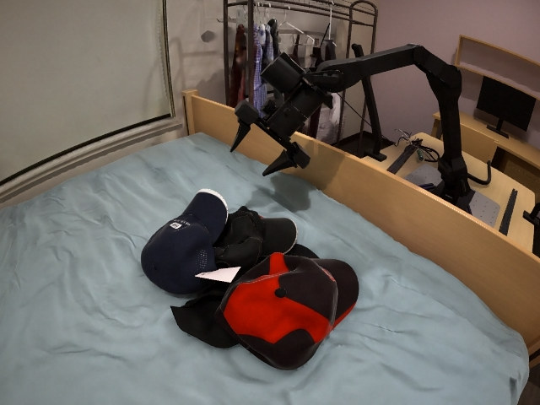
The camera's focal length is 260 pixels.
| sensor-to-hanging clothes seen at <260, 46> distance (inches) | 49.1 |
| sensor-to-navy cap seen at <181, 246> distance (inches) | 17.6 |
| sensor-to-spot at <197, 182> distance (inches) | 31.4 |
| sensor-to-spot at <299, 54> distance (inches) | 77.5 |
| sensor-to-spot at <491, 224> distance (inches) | 23.0 |
